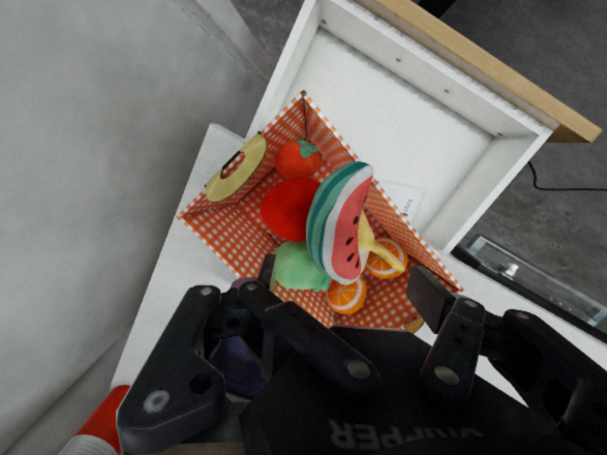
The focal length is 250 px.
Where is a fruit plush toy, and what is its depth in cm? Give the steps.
Position in the image: (297, 161)
Endpoints: (274, 159), (320, 157)
Apparent span = √((320 - 274)² + (159 - 157)²) = 46 px
Physical span ≈ 5.3 cm
Depth = focal length × physical span / apparent span = 250 × 5.3 / 46 = 28.8 cm
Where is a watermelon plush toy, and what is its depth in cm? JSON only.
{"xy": [329, 223], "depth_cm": 21.5}
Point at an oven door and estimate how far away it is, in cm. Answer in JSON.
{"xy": [596, 312], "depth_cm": 68.7}
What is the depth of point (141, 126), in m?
0.321
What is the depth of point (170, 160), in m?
0.431
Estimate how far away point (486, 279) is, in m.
0.364
